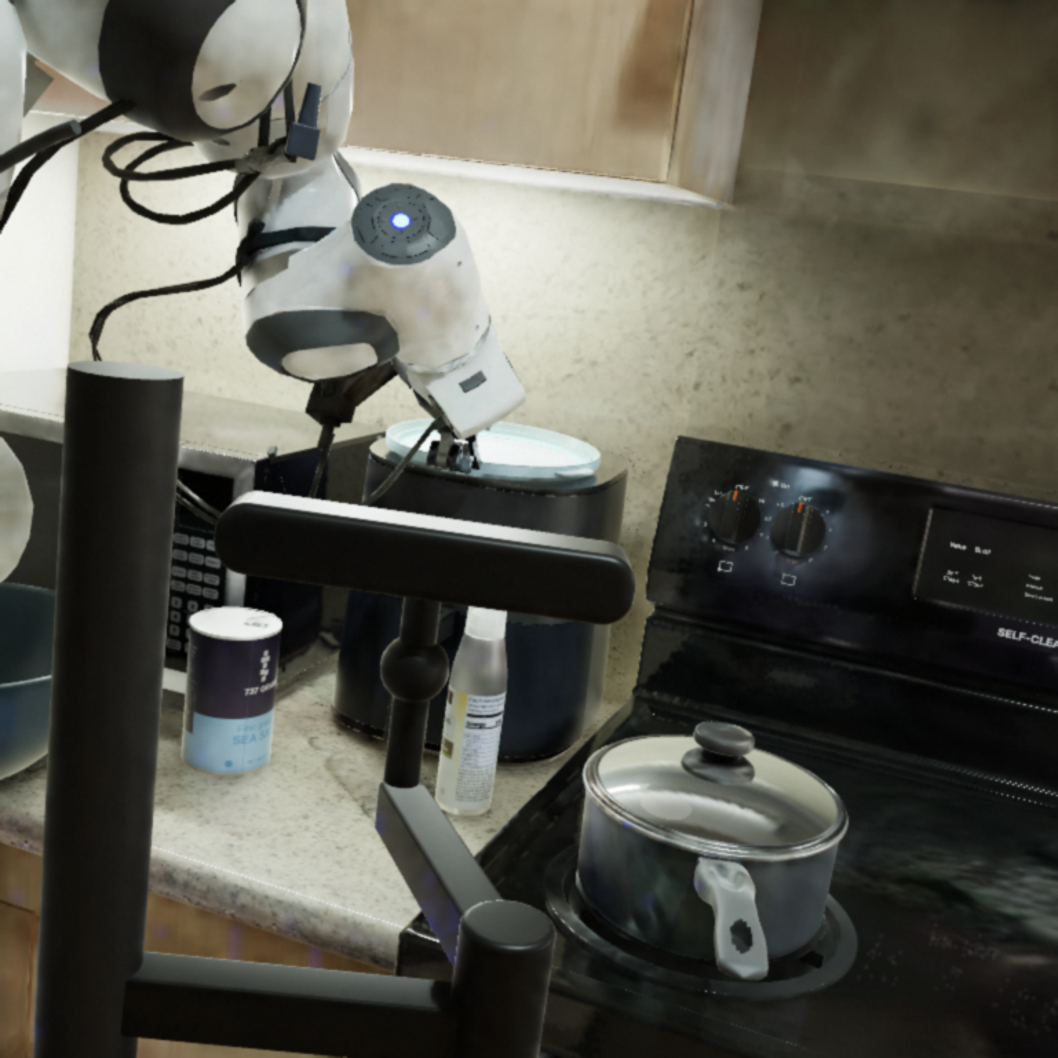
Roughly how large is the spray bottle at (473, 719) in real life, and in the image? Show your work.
Actual span ≈ 16.8 cm
Edges: (460, 815), (484, 639)
Apparent span = √((484 − 460)² + (815 − 639)²) = 178 px
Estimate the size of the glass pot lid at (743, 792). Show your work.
Actual span ≈ 18.9 cm
Edges: (593, 755), (847, 818)
Apparent span = √((847 − 593)² + (818 − 755)²) = 262 px
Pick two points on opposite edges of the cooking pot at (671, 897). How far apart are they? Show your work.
Actual span ≈ 17.7 cm
Edges: (580, 837), (825, 907)
Apparent span = √((825 − 580)² + (907 − 837)²) = 255 px
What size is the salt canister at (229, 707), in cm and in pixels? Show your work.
Actual span ≈ 16.0 cm
Edges: (226, 775), (236, 607)
Apparent span = √((236 − 226)² + (775 − 607)²) = 168 px
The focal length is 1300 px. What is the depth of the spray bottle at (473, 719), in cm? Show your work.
Depth = focal length × actual span / apparent span = 1300 × 16.8 / 178 = 122.7 cm
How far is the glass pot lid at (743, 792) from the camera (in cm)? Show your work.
Depth = focal length × actual span / apparent span = 1300 × 18.9 / 262 = 93.8 cm
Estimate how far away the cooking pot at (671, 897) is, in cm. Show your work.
Depth = focal length × actual span / apparent span = 1300 × 17.7 / 255 = 90.2 cm
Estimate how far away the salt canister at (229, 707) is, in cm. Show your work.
Depth = focal length × actual span / apparent span = 1300 × 16.0 / 168 = 123.8 cm
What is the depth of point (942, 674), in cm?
131.4
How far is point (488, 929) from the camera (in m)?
0.444
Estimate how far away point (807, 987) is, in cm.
88.4
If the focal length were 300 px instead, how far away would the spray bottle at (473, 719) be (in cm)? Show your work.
Depth = focal length × actual span / apparent span = 300 × 16.8 / 178 = 28.3 cm
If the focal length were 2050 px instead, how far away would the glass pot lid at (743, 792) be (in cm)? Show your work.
Depth = focal length × actual span / apparent span = 2050 × 18.9 / 262 = 147.9 cm
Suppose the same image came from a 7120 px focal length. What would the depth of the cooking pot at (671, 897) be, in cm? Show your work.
Depth = focal length × actual span / apparent span = 7120 × 17.7 / 255 = 494.2 cm
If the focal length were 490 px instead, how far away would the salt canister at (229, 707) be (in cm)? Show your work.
Depth = focal length × actual span / apparent span = 490 × 16.0 / 168 = 46.7 cm
